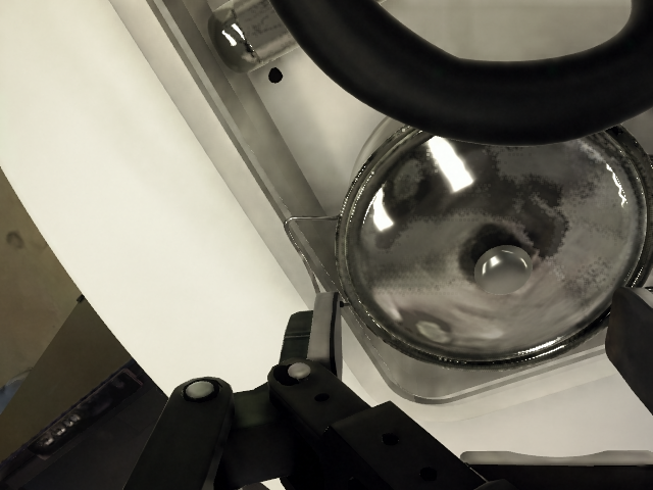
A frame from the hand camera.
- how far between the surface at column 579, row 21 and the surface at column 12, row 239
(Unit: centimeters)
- 109.9 centimeters
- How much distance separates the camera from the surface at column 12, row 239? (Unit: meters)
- 1.064 meters
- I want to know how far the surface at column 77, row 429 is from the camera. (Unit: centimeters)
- 58.7 centimeters
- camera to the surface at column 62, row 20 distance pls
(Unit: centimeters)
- 19.1 centimeters
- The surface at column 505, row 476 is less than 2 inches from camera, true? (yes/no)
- no
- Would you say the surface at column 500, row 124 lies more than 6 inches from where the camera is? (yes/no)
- no
